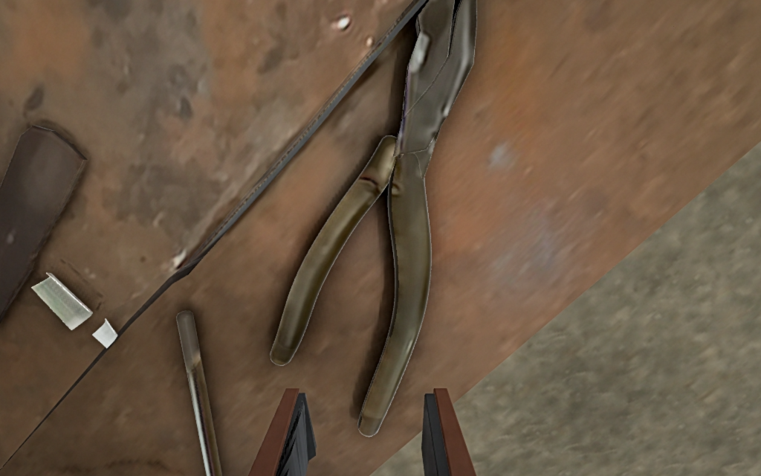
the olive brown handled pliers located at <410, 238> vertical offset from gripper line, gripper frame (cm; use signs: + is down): -4.3
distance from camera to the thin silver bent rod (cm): 18.6
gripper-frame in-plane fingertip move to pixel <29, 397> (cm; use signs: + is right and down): (-18.8, 5.2)
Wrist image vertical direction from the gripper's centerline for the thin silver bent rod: down
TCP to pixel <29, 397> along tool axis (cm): 5.9
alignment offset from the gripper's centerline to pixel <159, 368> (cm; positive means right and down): (-11.5, 3.5)
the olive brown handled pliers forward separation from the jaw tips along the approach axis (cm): 5.7
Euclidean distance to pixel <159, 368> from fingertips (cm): 13.5
